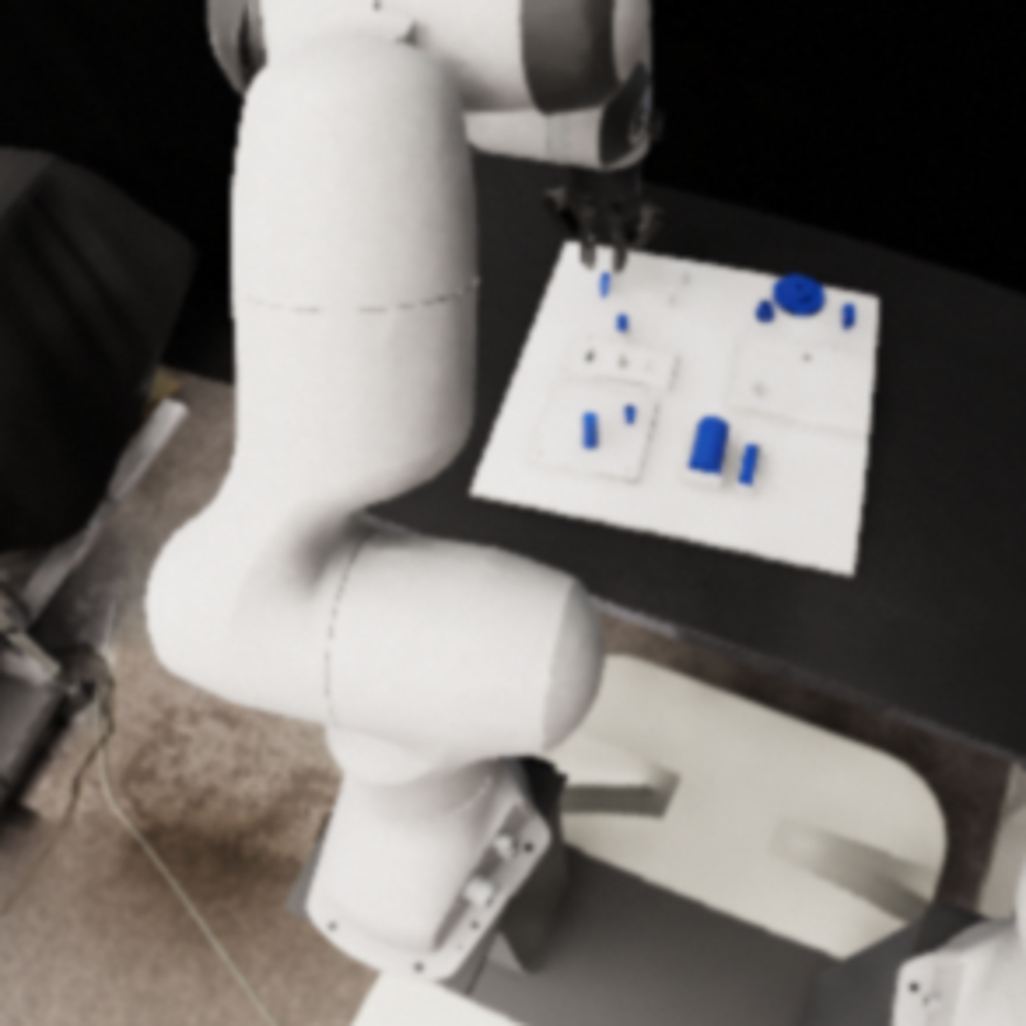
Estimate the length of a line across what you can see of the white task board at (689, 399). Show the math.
True size ~ 38.3 cm
Endpoints: (519, 363), (868, 437)
Apparent size = sqrt((868 - 519)**2 + (437 - 363)**2) = 357 px
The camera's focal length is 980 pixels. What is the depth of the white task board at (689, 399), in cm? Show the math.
Depth = focal length * true size / apparent size = 980 * 38.3 / 357 = 105.1 cm
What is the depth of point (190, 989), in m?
1.511
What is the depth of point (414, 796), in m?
0.610
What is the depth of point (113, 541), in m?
2.003
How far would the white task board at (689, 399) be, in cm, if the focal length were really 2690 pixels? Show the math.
Depth = focal length * true size / apparent size = 2690 * 38.3 / 357 = 288.6 cm
